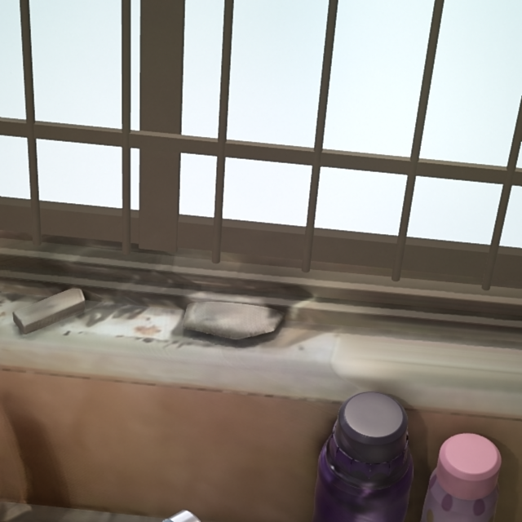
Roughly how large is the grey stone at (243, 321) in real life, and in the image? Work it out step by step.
Physical span ≈ 9.5 cm
Endpoints: (185, 314), (277, 326)
Span in pixels = √((277 − 185)² + (326 − 314)²) = 93 px
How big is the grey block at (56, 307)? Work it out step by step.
Physical span ≈ 7.4 cm
Endpoints: (16, 324), (83, 297)
Span in pixels = √((83 − 16)² + (324 − 297)²) = 72 px
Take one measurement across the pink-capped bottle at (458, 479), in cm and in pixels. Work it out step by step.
Physical span ≈ 6.9 cm
Endpoints: (431, 475), (499, 487)
Span in pixels = √((499 − 431)² + (487 − 475)²) = 69 px
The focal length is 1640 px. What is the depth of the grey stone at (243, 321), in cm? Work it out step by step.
Distance from the camera = focal length × physical span ÷ span in pixels = 1640 × 9.5 ÷ 93 = 167.5 cm
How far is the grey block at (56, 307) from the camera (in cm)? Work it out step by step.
Distance from the camera = focal length × physical span ÷ span in pixels = 1640 × 7.4 ÷ 72 = 168.6 cm
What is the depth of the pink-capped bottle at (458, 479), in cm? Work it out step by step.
Distance from the camera = focal length × physical span ÷ span in pixels = 1640 × 6.9 ÷ 69 = 164.0 cm
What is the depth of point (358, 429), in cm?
160.0
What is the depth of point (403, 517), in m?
1.693
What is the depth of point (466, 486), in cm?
162.7
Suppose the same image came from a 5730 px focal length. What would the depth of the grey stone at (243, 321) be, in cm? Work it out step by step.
Distance from the camera = focal length × physical span ÷ span in pixels = 5730 × 9.5 ÷ 93 = 585.3 cm
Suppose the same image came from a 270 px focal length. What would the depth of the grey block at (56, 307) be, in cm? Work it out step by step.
Distance from the camera = focal length × physical span ÷ span in pixels = 270 × 7.4 ÷ 72 = 27.8 cm
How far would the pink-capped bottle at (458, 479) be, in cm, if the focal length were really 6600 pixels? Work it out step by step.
Distance from the camera = focal length × physical span ÷ span in pixels = 6600 × 6.9 ÷ 69 = 660.0 cm
